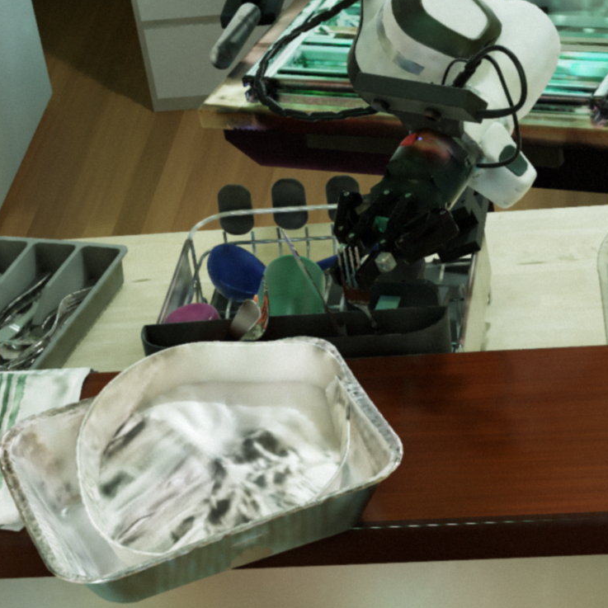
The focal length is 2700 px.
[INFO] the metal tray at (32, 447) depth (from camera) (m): 2.42
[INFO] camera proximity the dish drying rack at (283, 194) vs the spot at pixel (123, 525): spot at pixel (123, 525)
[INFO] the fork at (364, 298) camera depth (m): 2.55
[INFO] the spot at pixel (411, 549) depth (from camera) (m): 2.34
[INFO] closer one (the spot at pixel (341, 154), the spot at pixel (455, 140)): spot at pixel (455, 140)
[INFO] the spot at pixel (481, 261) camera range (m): 2.78
